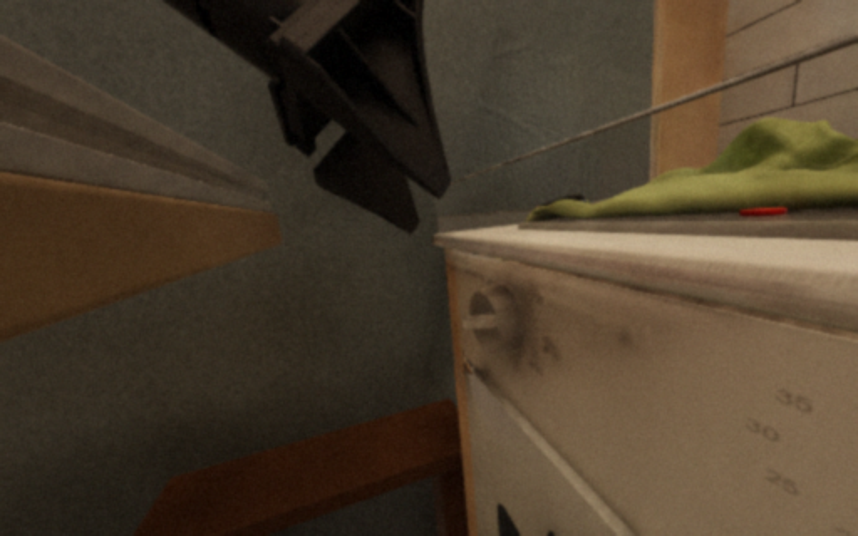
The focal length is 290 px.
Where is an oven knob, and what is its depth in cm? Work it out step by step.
Pixel: (505, 329)
Endpoints: (482, 288), (504, 353)
Size in pixels = sqrt((504 - 482)**2 + (353 - 288)**2) = 69 px
Actual size ~ 3.4 cm
Distance = focal length * actual size / size in pixels = 290 * 3.4 / 69 = 14.3 cm
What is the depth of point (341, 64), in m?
0.131
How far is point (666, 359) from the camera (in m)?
0.077
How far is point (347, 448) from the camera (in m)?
0.300
